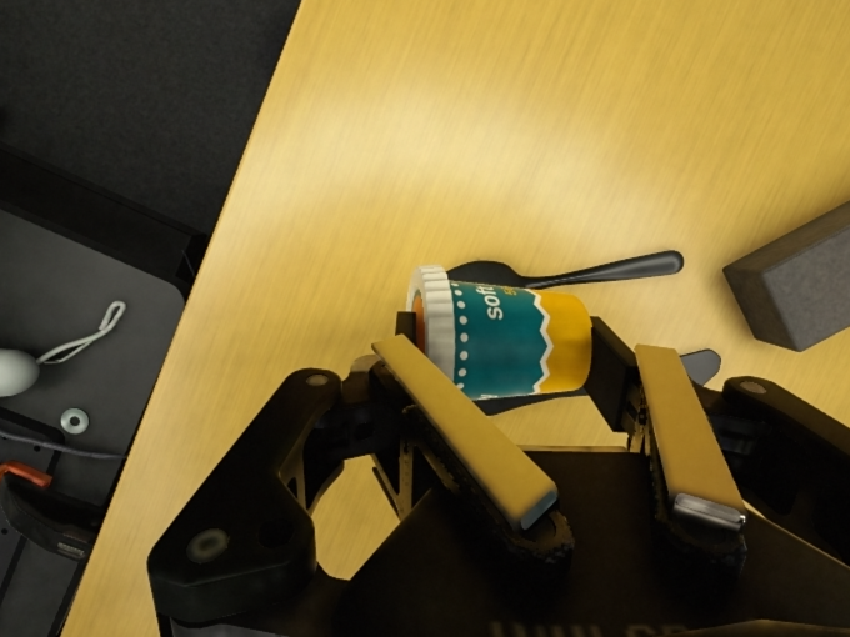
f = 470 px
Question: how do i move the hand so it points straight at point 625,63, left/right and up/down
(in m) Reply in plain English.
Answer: Shift 0.09 m to the right and 0.10 m up.

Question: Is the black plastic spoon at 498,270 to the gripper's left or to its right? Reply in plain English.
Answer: I'd say right.

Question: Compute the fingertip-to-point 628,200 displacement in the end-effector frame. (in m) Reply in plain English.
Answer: Estimate: 0.09 m to the right, 0.03 m up and 0.11 m forward.

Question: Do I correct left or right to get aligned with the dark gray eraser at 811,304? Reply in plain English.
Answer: For the dark gray eraser at 811,304, it's right.

